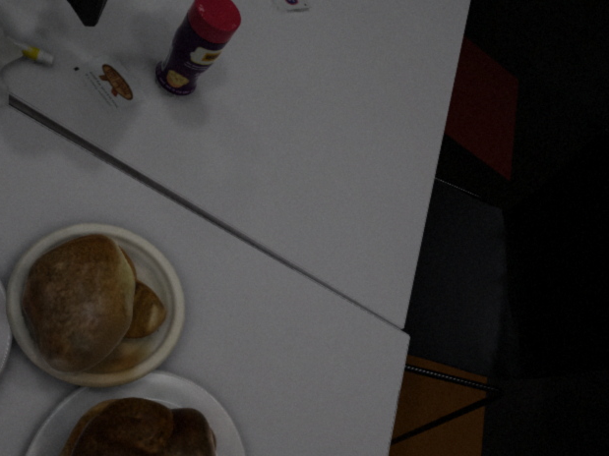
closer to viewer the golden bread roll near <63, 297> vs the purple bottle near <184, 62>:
the golden bread roll
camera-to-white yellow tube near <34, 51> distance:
24.1 in
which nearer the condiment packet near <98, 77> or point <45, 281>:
point <45, 281>
